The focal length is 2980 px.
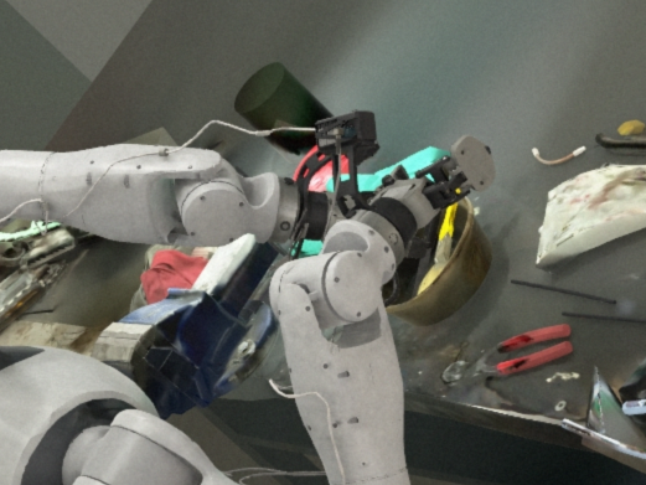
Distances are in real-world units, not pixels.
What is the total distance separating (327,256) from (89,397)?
0.375 meters

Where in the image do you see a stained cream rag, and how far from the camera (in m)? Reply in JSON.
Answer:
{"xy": [626, 207], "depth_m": 3.399}

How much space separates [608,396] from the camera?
3107 millimetres

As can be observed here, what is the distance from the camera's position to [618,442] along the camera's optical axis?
3057 millimetres

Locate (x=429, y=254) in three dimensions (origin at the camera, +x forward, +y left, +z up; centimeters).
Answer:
(360.4, -12.9, -1.5)

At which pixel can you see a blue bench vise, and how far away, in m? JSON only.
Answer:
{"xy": [244, 335], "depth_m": 3.821}

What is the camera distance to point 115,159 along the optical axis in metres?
3.403

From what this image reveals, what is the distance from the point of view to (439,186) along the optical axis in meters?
3.129

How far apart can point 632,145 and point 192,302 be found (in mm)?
626

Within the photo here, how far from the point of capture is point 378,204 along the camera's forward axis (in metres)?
3.133

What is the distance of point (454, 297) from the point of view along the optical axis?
3534mm

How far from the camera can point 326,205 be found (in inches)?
134.60

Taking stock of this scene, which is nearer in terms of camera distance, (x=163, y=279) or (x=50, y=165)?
(x=50, y=165)

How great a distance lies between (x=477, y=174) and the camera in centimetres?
315.7

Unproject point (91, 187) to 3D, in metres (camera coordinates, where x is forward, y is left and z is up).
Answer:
(3.404, 0.265, 0.062)

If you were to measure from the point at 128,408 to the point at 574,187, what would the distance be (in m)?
0.600

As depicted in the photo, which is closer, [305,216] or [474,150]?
[474,150]

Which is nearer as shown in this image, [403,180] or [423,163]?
[403,180]

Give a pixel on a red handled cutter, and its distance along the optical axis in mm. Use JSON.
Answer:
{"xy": [453, 371], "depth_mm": 3461}

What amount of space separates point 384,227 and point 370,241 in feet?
0.100
